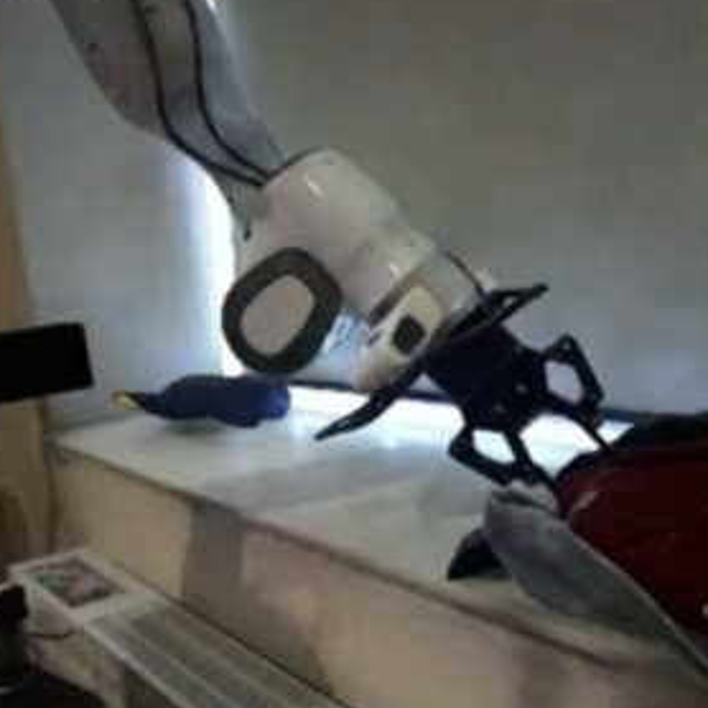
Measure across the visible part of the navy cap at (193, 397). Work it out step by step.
Actual span: about 27.0 cm
Opposite edges: (114, 392), (290, 405)
Span in pixels = sqrt((290 - 114)^2 + (405 - 392)^2) = 176 px
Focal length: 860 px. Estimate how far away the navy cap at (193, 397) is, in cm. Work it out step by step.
Depth = focal length * actual span / span in pixels = 860 * 27.0 / 176 = 131.9 cm
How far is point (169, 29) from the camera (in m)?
0.630
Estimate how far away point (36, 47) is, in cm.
130.7
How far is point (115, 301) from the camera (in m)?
1.438
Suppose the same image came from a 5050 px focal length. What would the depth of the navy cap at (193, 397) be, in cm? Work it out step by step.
Depth = focal length * actual span / span in pixels = 5050 * 27.0 / 176 = 774.7 cm
